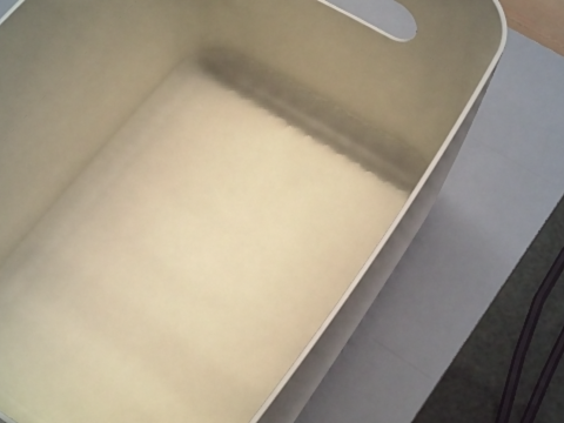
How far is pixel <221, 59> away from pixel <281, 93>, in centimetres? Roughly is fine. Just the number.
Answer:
4
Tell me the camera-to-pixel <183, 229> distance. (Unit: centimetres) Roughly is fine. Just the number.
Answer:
51
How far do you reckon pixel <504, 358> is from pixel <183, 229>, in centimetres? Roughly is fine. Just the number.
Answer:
74
